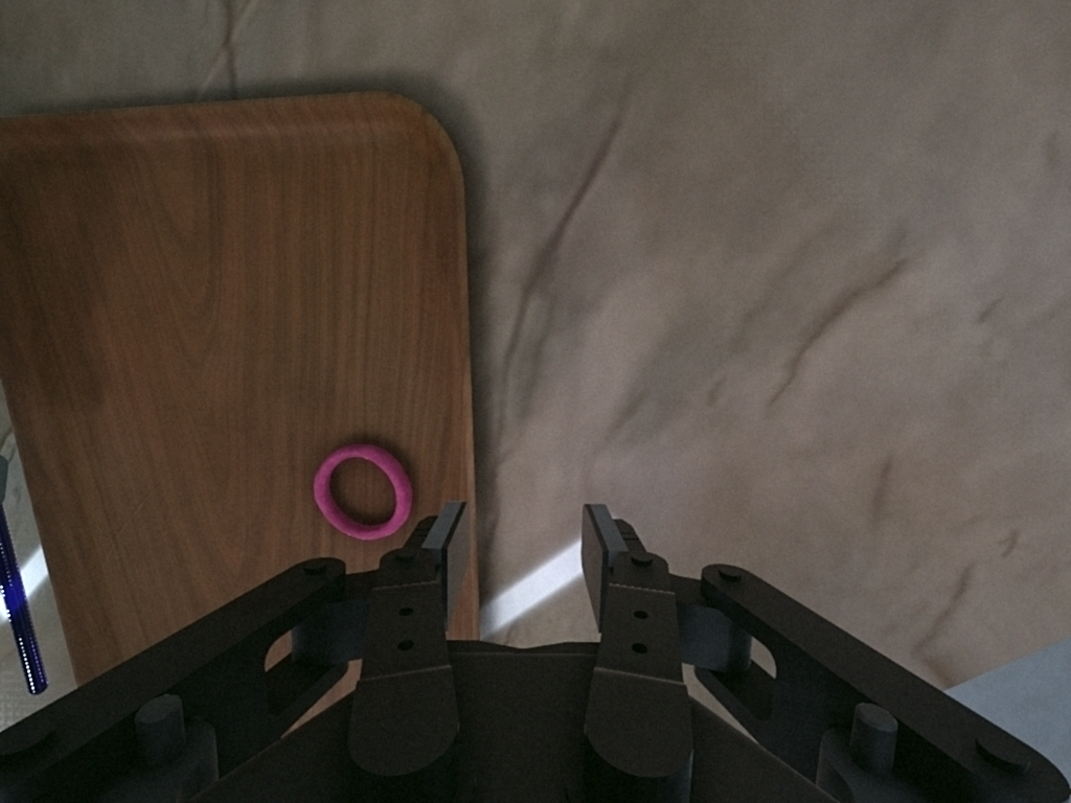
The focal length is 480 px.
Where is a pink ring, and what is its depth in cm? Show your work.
Position in the image: (351, 529)
Opposite edges: (329, 456), (399, 526)
Apparent span = sqrt((399 - 329)^2 + (526 - 456)^2) = 99 px
Actual span ≈ 4.0 cm
Depth = focal length * actual span / apparent span = 480 * 4.0 / 99 = 19.4 cm
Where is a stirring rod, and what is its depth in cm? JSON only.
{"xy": [24, 638], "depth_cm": 19.6}
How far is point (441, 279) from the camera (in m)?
0.173
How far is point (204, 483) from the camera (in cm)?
21.5
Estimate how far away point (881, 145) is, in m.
0.144
